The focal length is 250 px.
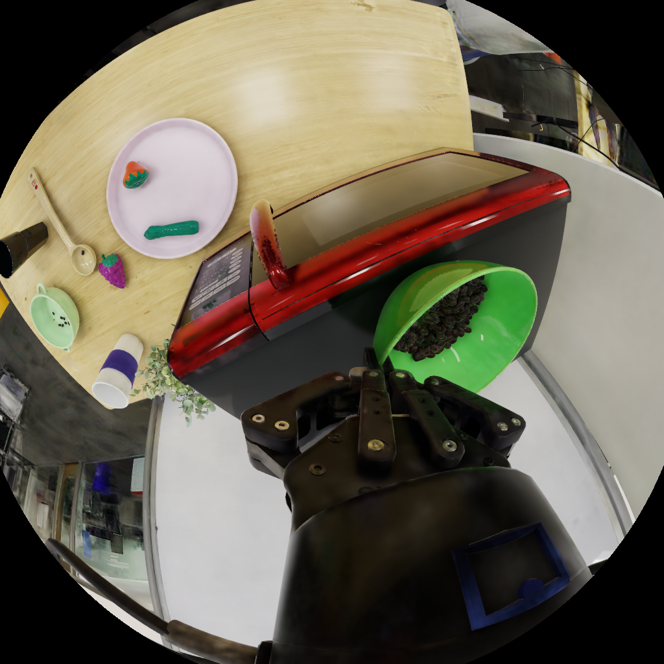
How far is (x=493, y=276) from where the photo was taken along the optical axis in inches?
6.64

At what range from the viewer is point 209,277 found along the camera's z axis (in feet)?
0.92

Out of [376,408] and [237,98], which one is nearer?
[376,408]

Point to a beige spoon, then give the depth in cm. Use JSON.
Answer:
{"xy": [82, 265], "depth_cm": 30.5}

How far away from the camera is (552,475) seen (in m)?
0.29

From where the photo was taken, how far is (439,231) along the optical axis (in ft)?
0.56

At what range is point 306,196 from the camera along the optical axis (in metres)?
0.35

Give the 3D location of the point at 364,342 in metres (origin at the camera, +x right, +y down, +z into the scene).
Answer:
(0.030, 0.010, 0.231)

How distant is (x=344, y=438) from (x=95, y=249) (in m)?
0.56

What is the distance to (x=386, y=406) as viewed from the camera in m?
0.09

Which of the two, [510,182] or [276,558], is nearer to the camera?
[510,182]

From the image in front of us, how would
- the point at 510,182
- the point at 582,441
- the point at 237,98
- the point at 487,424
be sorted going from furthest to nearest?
the point at 582,441, the point at 237,98, the point at 510,182, the point at 487,424

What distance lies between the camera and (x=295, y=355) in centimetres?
21.8

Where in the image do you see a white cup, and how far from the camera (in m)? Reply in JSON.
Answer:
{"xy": [123, 371], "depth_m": 0.371}

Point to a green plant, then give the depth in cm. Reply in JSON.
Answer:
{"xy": [193, 397], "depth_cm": 34.8}

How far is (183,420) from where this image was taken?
57.7 cm

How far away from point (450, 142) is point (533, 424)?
612 mm

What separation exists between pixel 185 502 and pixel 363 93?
91.2cm

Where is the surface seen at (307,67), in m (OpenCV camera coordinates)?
(-0.040, -0.423, 0.229)

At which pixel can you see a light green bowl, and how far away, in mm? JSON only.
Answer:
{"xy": [52, 334], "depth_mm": 329}

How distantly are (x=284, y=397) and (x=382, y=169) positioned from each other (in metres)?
0.37
